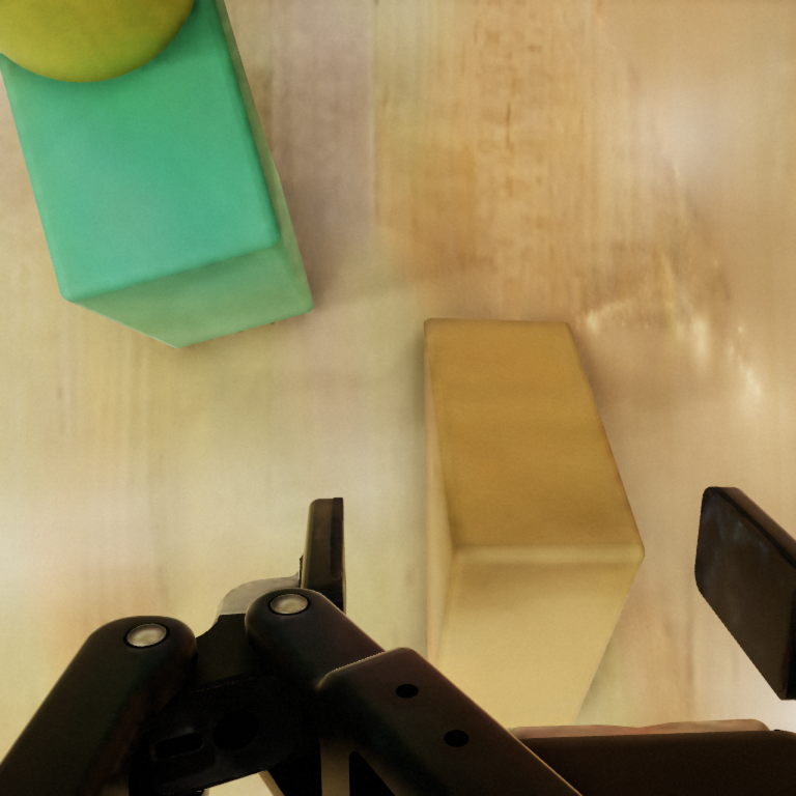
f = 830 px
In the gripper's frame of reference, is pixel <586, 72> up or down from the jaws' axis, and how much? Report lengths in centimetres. Up by 9.1 centimeters
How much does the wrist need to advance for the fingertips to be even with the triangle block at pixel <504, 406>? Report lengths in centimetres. 2.5 centimeters
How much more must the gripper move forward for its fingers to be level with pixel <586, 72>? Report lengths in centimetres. 7.7 centimeters
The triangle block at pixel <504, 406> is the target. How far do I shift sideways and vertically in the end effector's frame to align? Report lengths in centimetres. Right by 0.1 centimeters, up by 1.6 centimeters
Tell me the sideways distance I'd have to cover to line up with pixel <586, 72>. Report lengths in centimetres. Right by 2.8 centimeters
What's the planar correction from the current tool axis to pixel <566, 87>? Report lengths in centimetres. Right by 2.3 centimeters, up by 8.7 centimeters
